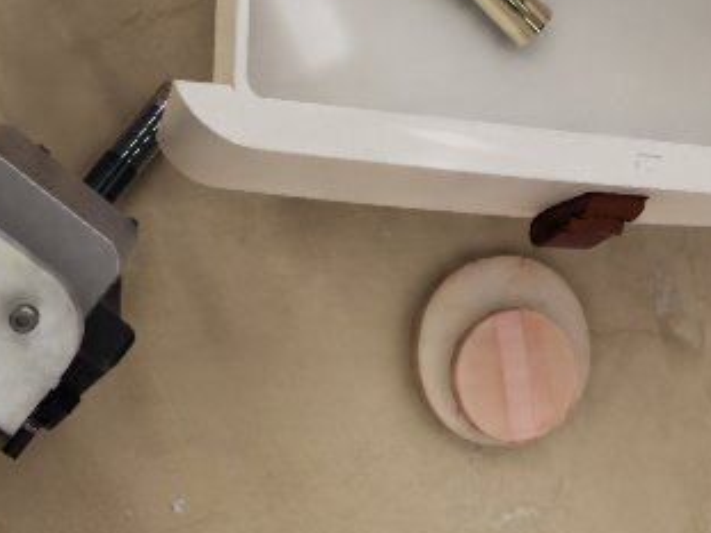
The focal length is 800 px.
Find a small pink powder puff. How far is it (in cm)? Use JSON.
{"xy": [538, 380], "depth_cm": 36.2}
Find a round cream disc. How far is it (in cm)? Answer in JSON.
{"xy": [520, 280], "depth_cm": 37.0}
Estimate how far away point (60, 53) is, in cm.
33.5
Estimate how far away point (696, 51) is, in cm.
31.0
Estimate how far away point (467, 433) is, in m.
0.365
